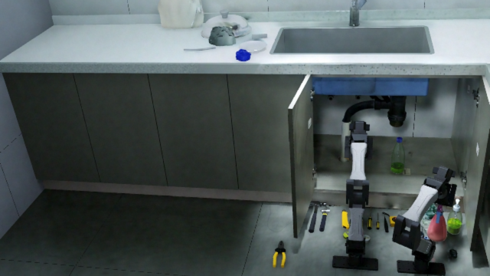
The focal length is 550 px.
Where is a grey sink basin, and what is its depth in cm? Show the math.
Pixel: (289, 37)
Endpoints: (274, 40), (431, 39)
Size in pixels = sqrt((431 - 274)^2 + (40 - 39)^2) = 157 px
Actual size: about 74.5 cm
Depth = focal length * actual size / size in pixels = 550 * 74.5 / 157 = 261.0 cm
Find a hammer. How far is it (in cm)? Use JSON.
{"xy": [312, 202], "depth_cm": 282.2}
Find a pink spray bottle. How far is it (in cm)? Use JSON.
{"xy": [441, 230], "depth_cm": 248.3}
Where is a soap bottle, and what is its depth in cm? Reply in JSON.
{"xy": [452, 225], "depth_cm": 252.9}
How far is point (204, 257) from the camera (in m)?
2.559
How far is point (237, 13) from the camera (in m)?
2.958
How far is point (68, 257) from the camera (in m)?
2.637
